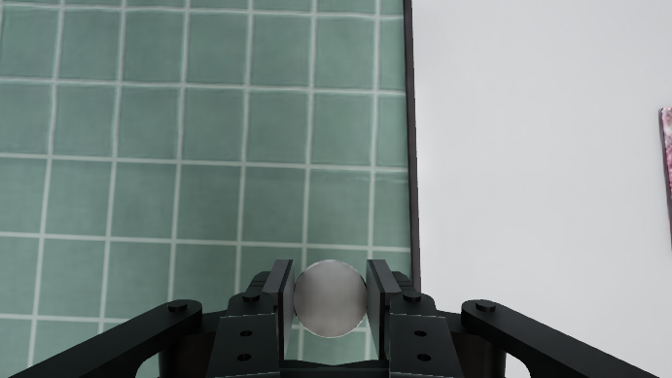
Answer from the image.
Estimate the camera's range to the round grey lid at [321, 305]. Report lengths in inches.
Roughly 5.9 inches.

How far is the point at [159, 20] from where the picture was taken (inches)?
Roughly 9.5 inches.

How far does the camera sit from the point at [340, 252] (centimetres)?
Roughly 23.1 centimetres.

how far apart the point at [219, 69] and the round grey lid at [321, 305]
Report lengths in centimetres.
Roughly 16.1 centimetres.

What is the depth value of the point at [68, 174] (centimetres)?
Roughly 23.2 centimetres.

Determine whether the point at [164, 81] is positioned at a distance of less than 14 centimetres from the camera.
No.

